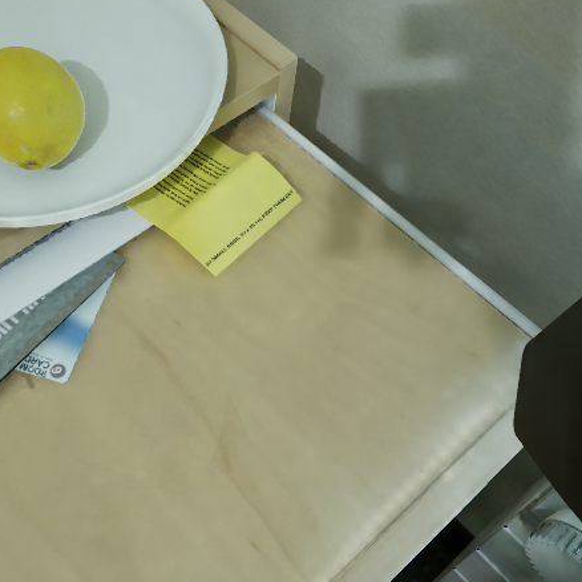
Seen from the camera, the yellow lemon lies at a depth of 437 mm.
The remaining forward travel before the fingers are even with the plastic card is 332 mm.
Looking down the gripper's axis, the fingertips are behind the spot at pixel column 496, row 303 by 367 mm.
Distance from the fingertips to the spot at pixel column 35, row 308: 393 mm.
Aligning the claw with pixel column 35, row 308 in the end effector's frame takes 106 mm left and 128 mm down.
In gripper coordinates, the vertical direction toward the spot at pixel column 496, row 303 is down.
